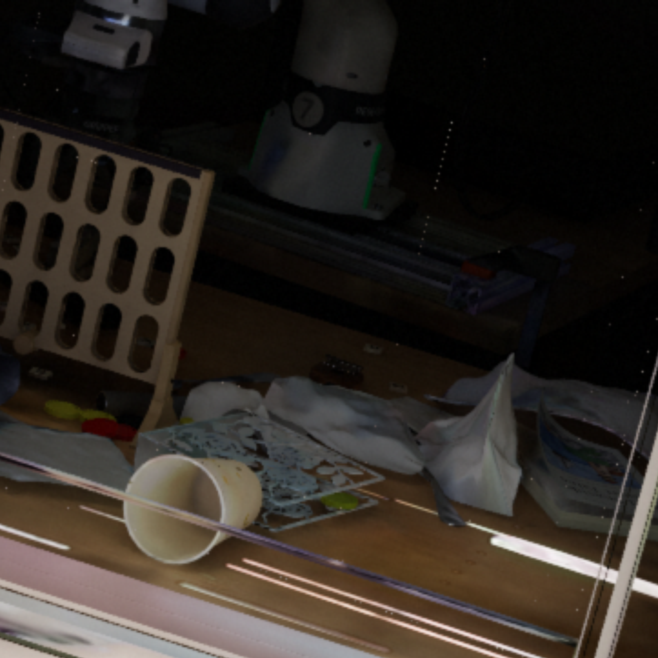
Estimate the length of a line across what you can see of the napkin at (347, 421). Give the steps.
True span ≈ 14.6 cm
Edges: (265, 396), (417, 444)
Apparent span = √((417 - 265)² + (444 - 396)²) = 159 px
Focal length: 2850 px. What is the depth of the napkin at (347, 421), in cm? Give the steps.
Depth = focal length × true span / apparent span = 2850 × 14.6 / 159 = 261.7 cm
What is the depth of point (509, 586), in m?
2.392
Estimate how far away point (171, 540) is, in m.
2.272
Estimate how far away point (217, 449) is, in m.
2.414
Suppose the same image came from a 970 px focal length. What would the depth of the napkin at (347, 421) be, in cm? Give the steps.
Depth = focal length × true span / apparent span = 970 × 14.6 / 159 = 89.1 cm
